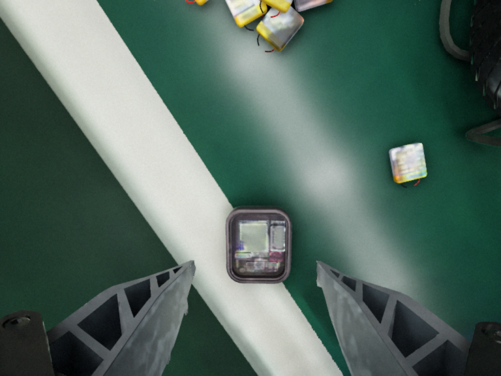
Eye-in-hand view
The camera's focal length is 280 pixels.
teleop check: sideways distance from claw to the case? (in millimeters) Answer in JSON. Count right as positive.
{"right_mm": 6}

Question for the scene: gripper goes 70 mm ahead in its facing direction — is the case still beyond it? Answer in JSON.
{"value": false}

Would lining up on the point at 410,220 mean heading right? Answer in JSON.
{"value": true}

